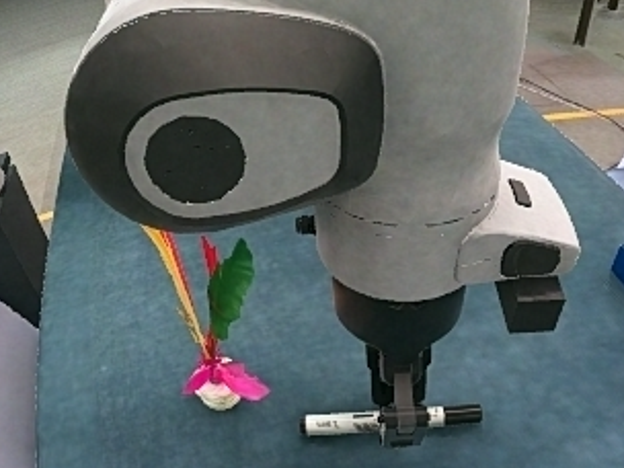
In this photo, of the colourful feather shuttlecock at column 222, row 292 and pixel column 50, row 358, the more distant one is pixel column 50, row 358.
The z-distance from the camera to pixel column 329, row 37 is 160 millimeters.
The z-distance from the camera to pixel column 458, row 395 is 425 millimeters.
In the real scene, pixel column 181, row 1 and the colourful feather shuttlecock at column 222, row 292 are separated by 236 millimeters, point to point.
